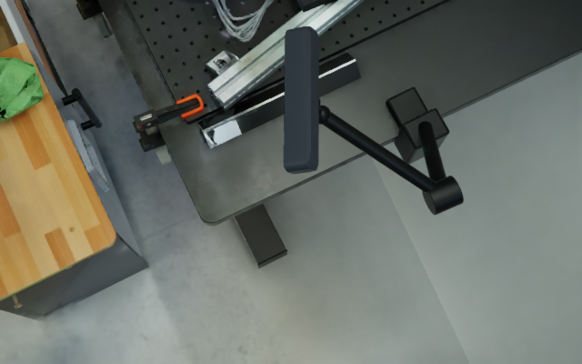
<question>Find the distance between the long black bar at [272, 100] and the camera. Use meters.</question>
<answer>It's about 1.29 m away.</answer>
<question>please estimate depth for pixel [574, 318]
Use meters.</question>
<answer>1.95 m.</answer>
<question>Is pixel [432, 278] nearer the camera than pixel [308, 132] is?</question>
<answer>no</answer>
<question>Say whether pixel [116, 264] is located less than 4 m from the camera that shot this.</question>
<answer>yes</answer>
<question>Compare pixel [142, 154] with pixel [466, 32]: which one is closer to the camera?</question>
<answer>Looks like pixel [466, 32].</answer>
